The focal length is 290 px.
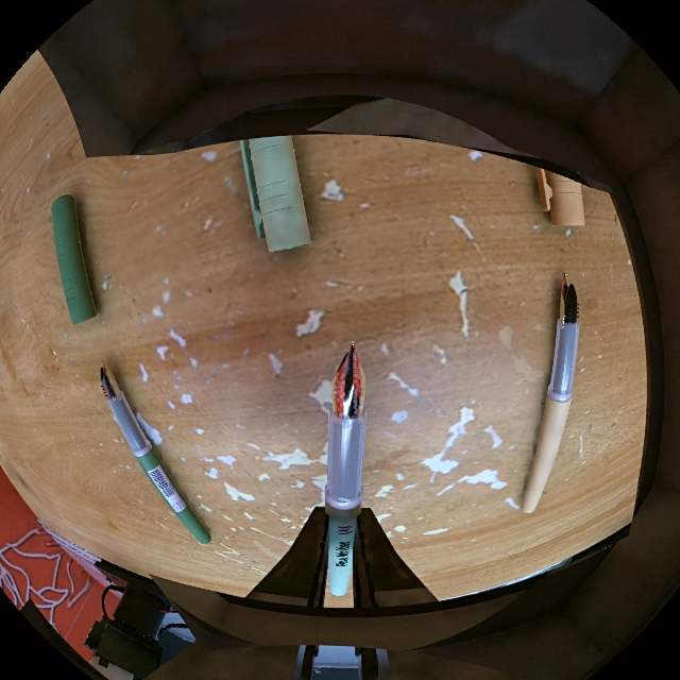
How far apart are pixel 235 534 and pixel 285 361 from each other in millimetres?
129

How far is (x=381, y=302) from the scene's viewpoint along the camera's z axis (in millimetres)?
94

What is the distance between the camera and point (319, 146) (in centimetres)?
7.8

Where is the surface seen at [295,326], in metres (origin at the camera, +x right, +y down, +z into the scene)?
(-0.015, -0.005, 0.098)

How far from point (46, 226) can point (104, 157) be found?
2.20 inches

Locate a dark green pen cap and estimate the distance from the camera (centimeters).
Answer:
[63,217], 7.4 centimeters

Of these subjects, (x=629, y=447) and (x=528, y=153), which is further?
(x=629, y=447)

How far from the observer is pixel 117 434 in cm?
12.3

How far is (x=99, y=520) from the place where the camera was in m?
0.168

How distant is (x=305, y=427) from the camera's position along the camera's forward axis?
0.112 m

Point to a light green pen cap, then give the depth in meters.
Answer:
(267, 160), 0.069 meters

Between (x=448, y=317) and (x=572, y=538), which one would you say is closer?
(x=448, y=317)

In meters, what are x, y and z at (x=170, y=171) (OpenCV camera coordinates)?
(-0.062, -0.062, 0.081)

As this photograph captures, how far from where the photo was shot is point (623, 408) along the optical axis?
10.5cm

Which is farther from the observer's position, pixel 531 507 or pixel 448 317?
pixel 531 507

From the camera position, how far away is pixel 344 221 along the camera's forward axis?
0.086 metres

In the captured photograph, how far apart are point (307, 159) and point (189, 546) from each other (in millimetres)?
249

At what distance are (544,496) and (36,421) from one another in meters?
0.367

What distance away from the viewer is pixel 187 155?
3.11 inches
